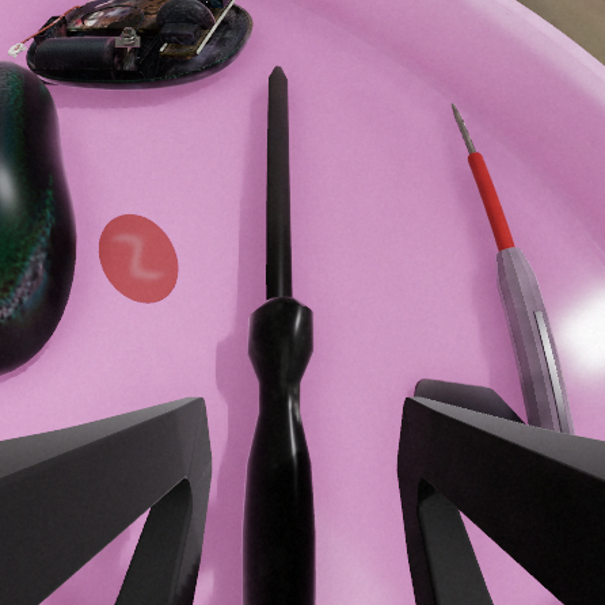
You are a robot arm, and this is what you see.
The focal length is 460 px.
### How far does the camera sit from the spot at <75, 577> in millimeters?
88 millimetres.

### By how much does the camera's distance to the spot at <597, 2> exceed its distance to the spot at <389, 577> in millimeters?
94 millimetres.

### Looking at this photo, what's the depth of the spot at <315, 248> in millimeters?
118 millimetres.

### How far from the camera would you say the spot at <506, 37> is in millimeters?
115 millimetres.

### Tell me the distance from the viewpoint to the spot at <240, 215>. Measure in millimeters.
122 millimetres.

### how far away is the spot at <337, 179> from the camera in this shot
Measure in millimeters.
126 millimetres.

